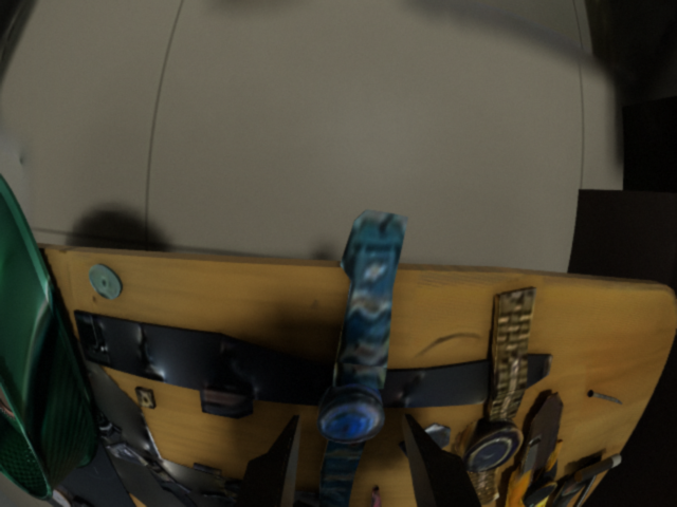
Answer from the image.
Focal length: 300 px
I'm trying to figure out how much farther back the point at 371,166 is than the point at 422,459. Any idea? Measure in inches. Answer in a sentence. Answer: The gap is 10.7 inches.
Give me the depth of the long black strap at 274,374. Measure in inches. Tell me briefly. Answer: Roughly 4.7 inches from the viewpoint.
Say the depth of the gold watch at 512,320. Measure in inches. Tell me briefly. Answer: Depth: 4.4 inches.
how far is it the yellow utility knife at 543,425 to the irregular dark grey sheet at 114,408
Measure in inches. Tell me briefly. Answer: About 9.7 inches, straight-line.
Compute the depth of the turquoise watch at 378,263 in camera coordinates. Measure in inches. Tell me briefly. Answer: Looks like 4.3 inches.
